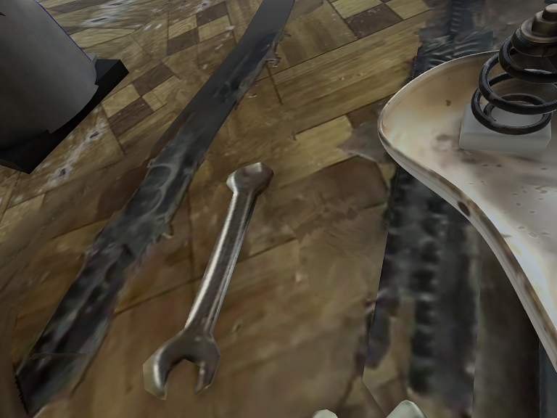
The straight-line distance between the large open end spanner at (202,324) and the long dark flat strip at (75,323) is ninety-four millimetres.
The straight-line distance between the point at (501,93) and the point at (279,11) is two hundred eighty-four millimetres.
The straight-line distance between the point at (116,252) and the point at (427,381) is two hundred eleven millimetres.
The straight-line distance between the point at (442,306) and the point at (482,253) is thirty-six millimetres.
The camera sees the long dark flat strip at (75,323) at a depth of two hundred eight millimetres.
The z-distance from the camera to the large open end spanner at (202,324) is one hundred eighty-two millimetres.
